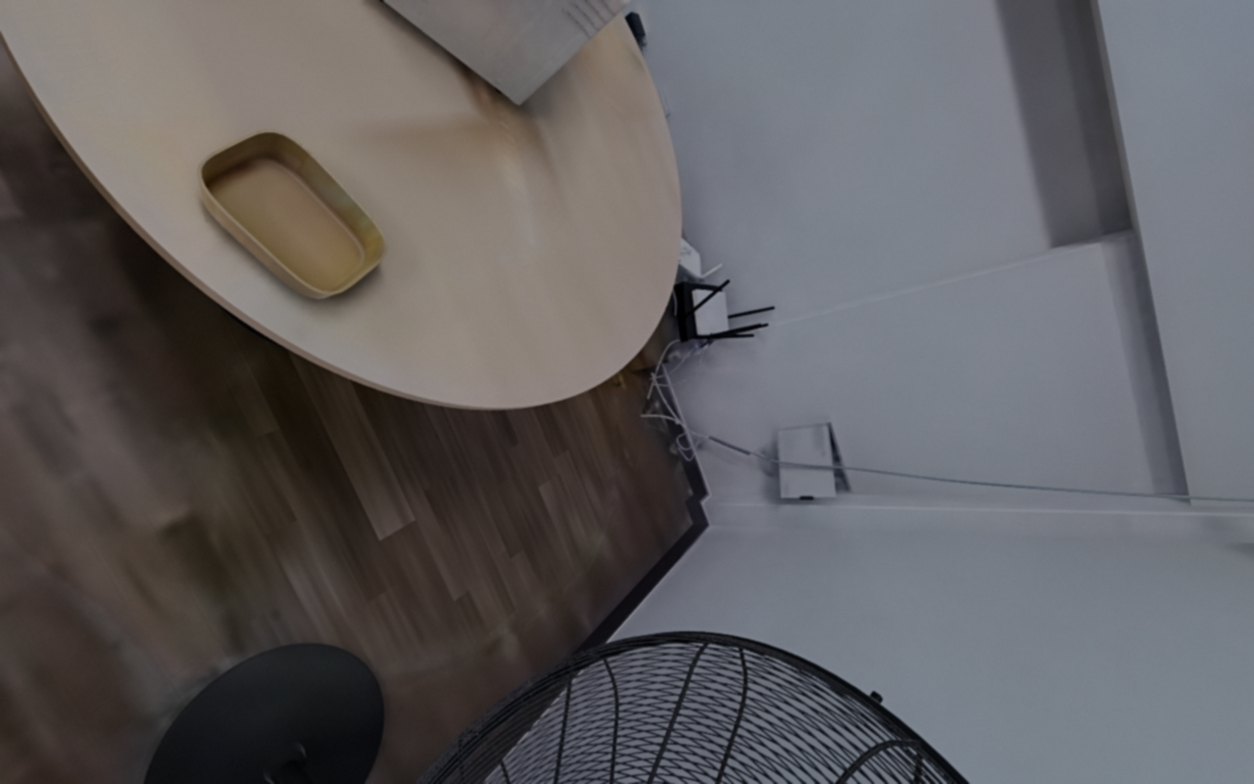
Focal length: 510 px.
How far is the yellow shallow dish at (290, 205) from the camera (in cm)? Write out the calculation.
Physical span ≈ 12.4 cm
Edges: (250, 251), (330, 172)
Span in pixels = √((330 − 250)² + (251 − 172)²) = 112 px
Distance = focal length × physical span ÷ span in pixels = 510 × 12.4 ÷ 112 = 56.5 cm
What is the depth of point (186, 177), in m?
0.52
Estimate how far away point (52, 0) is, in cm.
47.0
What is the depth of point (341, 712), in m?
1.14
